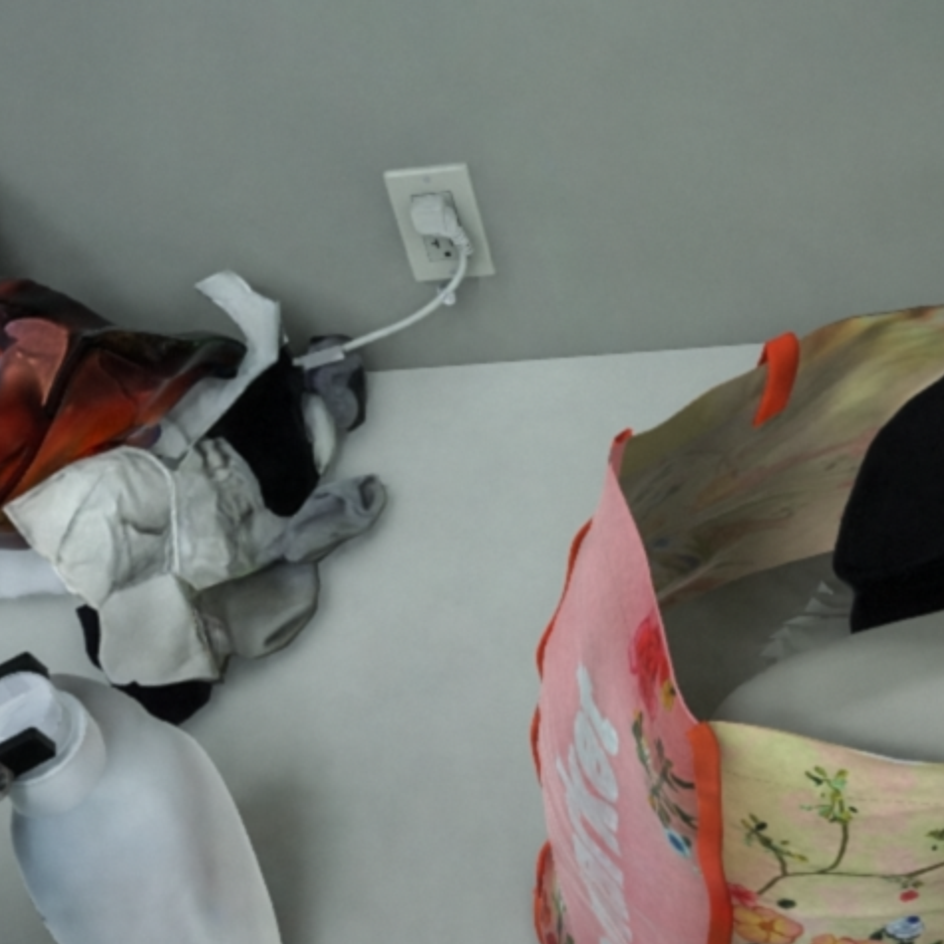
the off-white cloth at 163,621 grip opening: 7.6 centimeters
more distant: the translucent white jug at 150,839 or the grey sock at 289,589: the grey sock
straight-line distance the grey sock at 289,589 to the crumpled garment at 241,525: 6.3 centimeters
the off-white cloth at 163,621 range from camera: 109.1 centimeters
